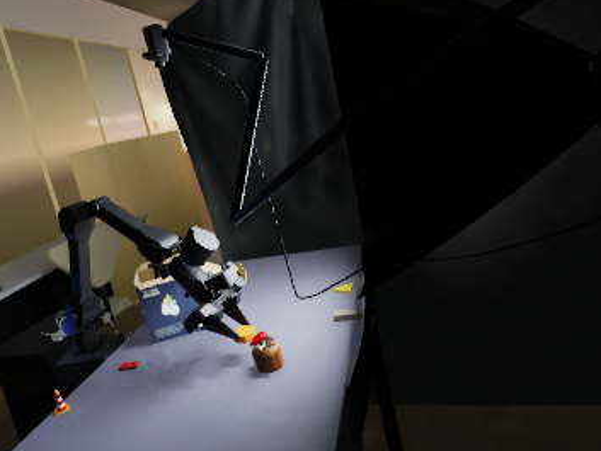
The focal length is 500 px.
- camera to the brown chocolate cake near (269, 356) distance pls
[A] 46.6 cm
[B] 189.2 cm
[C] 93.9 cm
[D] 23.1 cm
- C
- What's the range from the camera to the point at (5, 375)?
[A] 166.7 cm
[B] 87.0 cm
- A
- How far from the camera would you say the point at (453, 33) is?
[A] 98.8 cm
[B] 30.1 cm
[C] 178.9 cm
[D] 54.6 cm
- A
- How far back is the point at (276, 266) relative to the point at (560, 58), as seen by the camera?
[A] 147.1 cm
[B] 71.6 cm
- B
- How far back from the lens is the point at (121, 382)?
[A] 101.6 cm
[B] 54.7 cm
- A
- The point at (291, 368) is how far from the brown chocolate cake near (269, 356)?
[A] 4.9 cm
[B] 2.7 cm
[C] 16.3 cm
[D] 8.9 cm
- A
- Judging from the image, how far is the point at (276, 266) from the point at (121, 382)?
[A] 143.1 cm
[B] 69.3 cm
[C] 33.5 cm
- B
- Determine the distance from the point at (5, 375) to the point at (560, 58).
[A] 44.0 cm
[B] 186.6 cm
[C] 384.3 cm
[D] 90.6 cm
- B
